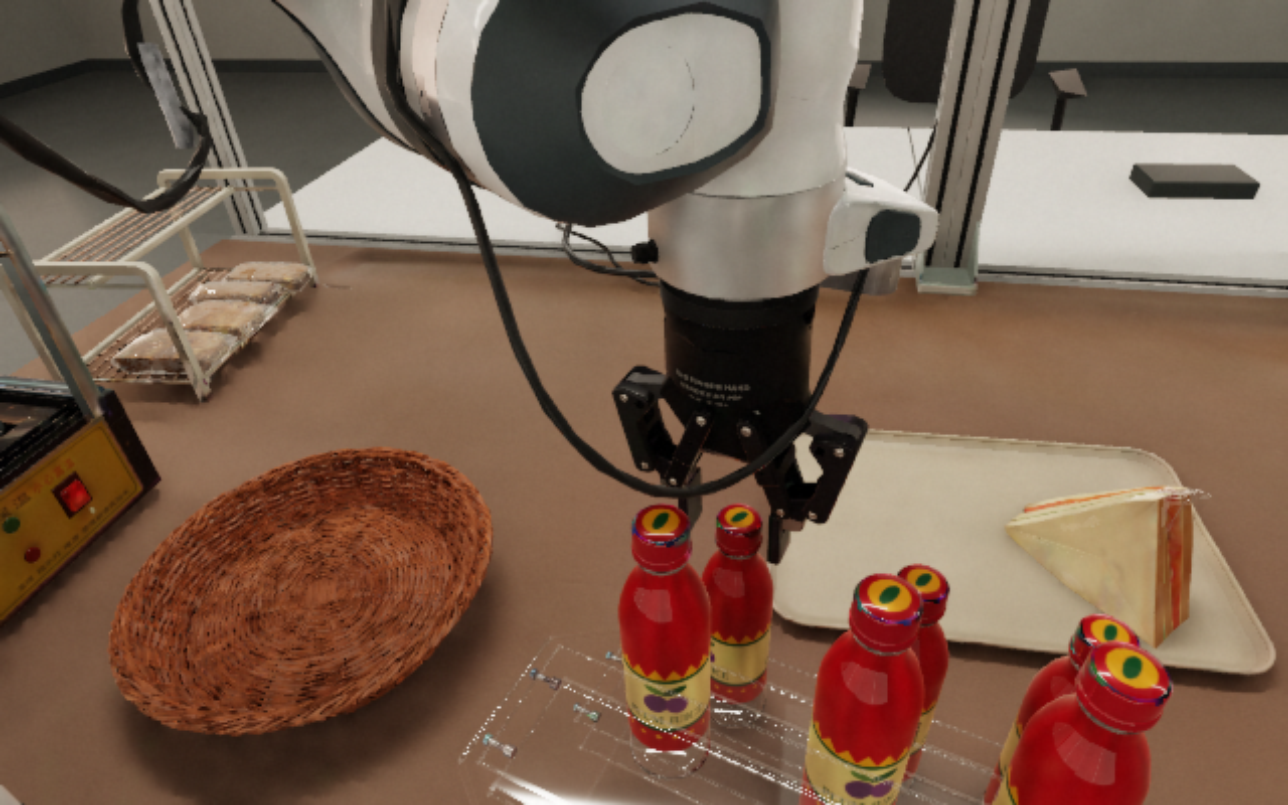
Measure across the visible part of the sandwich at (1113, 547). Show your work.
Real span ~ 10.9 cm
Edges: (1080, 595), (1155, 487)
Span in the image = sqrt((1155 - 1080)**2 + (595 - 487)**2) = 131 px
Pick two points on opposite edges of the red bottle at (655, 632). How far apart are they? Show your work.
Real span ~ 4.6 cm
Edges: (619, 632), (710, 632)
Span in the image = 710 - 619 = 91 px
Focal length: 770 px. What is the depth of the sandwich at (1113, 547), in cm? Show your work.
Distance from the camera = focal length * real span / span in the image = 770 * 10.9 / 131 = 64.1 cm
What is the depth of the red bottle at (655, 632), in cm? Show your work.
Distance from the camera = focal length * real span / span in the image = 770 * 4.6 / 91 = 38.9 cm
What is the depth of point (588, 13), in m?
0.217
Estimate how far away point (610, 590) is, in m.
0.673
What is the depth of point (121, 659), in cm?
57.1
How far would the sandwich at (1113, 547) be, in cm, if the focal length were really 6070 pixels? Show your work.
Distance from the camera = focal length * real span / span in the image = 6070 * 10.9 / 131 = 505.1 cm
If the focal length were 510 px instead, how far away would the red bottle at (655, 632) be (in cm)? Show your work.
Distance from the camera = focal length * real span / span in the image = 510 * 4.6 / 91 = 25.8 cm
